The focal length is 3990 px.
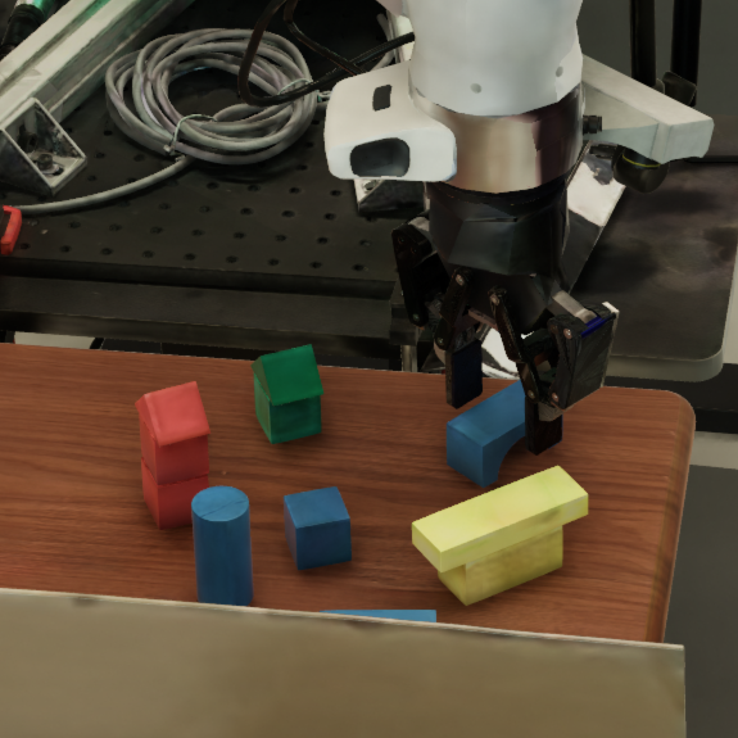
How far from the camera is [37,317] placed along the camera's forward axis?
2358 millimetres

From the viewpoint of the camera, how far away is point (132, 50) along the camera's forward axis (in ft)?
8.37

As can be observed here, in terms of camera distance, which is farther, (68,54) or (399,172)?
(68,54)

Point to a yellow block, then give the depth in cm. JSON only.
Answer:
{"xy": [503, 523], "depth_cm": 204.4}

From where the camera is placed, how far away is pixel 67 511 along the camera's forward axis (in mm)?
2132

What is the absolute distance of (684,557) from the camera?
3260mm

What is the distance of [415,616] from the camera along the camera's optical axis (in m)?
2.01

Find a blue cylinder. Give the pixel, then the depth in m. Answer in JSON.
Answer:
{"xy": [231, 555], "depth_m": 2.038}

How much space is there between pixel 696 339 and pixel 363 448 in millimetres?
249

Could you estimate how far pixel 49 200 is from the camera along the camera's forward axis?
2.43 m

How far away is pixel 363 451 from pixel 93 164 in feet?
1.24

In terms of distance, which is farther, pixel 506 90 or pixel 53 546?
pixel 53 546

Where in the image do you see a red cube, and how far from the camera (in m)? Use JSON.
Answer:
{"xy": [184, 457], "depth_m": 2.094}

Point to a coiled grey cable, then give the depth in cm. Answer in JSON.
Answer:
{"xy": [190, 57], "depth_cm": 253.6}

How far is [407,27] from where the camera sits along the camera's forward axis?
8.200 ft

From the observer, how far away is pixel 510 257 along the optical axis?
2037 millimetres

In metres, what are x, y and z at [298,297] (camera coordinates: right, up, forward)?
(-0.042, 0.043, 2.360)

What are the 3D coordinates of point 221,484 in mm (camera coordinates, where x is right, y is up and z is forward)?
(-80, -62, 2148)

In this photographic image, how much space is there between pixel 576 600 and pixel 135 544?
23.7 cm

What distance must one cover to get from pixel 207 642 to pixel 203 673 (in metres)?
0.03

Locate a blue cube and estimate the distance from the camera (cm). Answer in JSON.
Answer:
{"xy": [303, 516], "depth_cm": 207.7}

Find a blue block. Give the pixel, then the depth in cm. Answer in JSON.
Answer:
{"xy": [467, 442], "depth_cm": 212.9}
